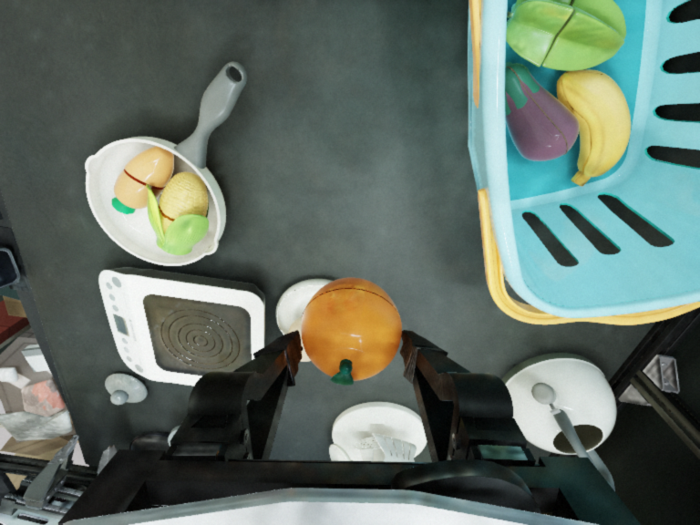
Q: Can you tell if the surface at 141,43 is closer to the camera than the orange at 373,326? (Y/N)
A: N.
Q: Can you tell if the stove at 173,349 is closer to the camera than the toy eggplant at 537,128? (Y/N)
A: N.
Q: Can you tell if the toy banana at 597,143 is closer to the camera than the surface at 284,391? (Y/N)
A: N.
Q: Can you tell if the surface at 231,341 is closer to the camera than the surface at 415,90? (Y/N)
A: N.
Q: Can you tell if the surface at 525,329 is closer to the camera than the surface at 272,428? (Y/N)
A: N.
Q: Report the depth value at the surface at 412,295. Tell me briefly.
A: It's 0.36 meters away.
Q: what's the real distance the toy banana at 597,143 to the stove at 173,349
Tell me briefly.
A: About 0.46 meters.
